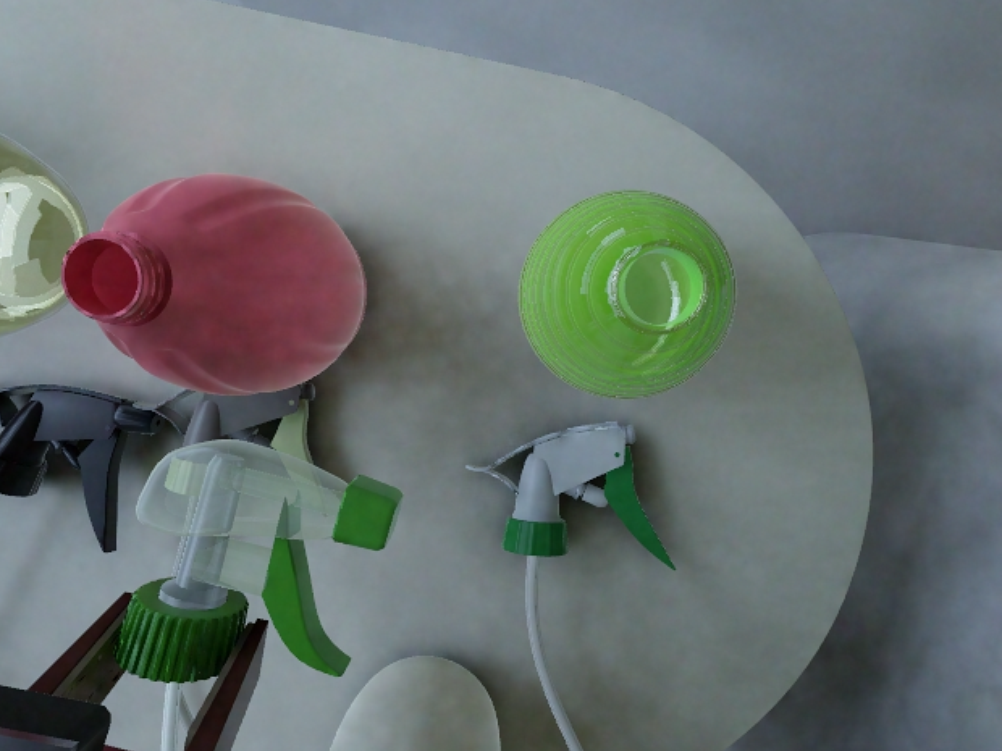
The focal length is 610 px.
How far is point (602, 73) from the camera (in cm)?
67.7
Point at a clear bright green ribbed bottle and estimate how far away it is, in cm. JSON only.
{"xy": [652, 262], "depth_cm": 29.7}
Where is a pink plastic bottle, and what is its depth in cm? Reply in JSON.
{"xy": [249, 320], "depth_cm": 20.5}
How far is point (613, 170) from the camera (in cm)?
29.5
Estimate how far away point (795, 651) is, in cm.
31.6
